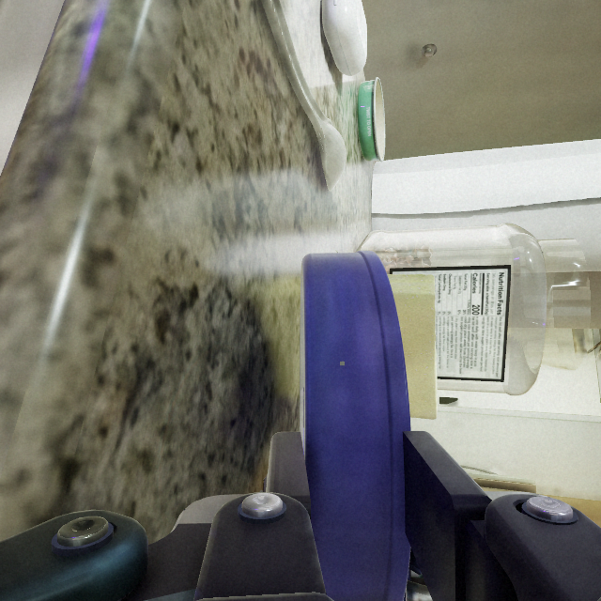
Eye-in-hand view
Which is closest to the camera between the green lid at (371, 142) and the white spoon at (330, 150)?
The white spoon
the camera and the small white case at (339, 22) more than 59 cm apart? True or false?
False
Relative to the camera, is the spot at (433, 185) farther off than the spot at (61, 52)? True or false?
True
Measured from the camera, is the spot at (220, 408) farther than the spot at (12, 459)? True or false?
True
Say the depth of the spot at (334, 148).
~25 cm
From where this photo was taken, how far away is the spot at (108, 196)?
~10 cm
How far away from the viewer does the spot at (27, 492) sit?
~8 cm
